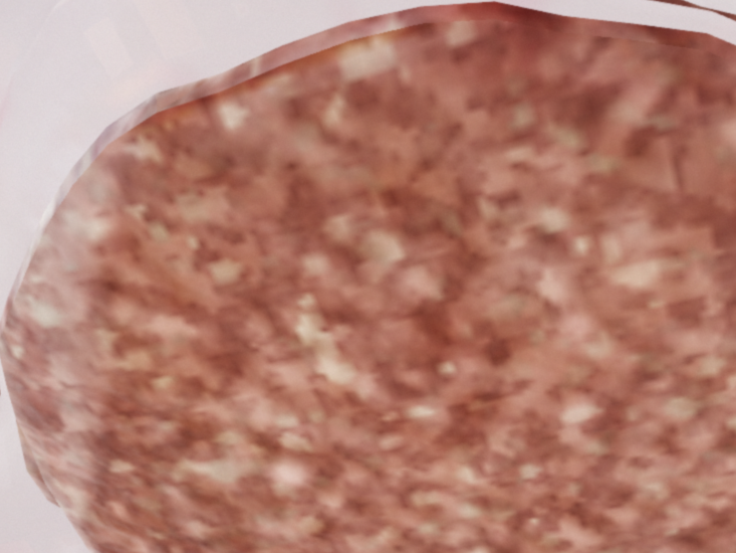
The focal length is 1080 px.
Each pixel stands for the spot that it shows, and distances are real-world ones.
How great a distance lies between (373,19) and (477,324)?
0.037 meters

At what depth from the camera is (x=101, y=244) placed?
117 mm

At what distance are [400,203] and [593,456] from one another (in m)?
0.044

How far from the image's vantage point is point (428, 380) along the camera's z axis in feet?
0.413

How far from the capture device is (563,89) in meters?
0.104

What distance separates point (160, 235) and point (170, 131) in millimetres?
13

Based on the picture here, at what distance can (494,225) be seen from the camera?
0.368 ft

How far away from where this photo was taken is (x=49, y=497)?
0.157m

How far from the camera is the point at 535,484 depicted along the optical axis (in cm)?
13.6

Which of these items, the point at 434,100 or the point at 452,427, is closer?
the point at 434,100

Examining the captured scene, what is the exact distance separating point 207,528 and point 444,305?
50mm

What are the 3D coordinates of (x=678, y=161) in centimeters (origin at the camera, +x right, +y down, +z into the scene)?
(3.1, -1.1, 10.6)

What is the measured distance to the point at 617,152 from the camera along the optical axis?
107 millimetres

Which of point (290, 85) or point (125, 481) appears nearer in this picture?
point (290, 85)

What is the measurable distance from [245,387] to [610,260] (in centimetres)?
4.5

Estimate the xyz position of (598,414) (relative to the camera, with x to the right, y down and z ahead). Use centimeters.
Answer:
(2.7, 1.6, 12.8)

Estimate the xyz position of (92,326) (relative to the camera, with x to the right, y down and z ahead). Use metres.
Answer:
(-0.031, 0.006, 0.123)

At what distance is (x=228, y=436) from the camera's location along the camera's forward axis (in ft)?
0.441

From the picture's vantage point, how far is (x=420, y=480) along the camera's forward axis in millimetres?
137

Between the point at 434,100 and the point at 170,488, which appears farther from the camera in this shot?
the point at 170,488
